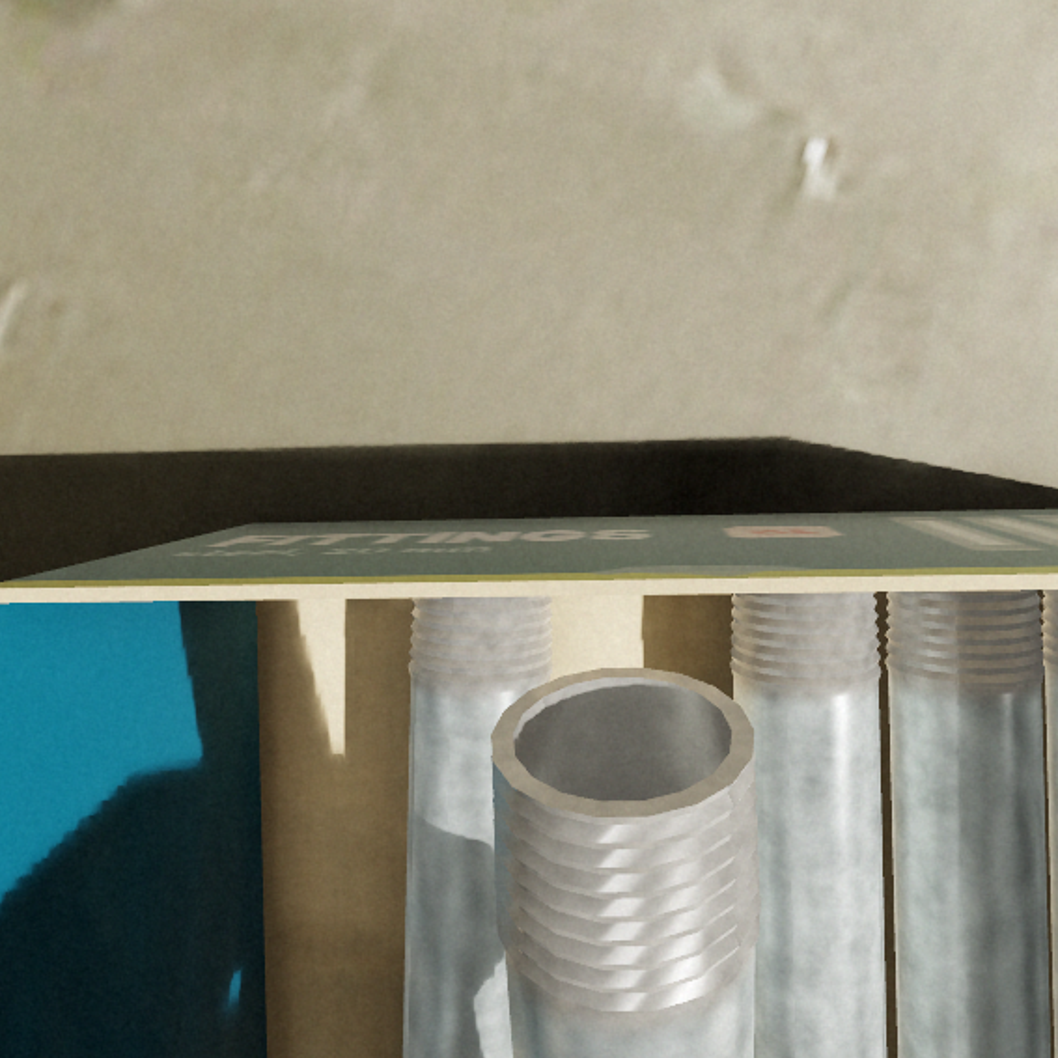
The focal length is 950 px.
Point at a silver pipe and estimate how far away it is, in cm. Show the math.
Pixel: (993, 775)
Endpoints: (895, 976), (1048, 972)
Size in pixels = √((1048 - 895)² + (976 - 972)²) = 153 px
True size ≈ 1.9 cm
Depth = focal length × true size / size in pixels = 950 × 1.9 / 153 = 11.8 cm
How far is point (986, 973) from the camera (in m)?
0.118
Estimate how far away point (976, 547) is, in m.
0.097
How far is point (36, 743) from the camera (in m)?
0.091
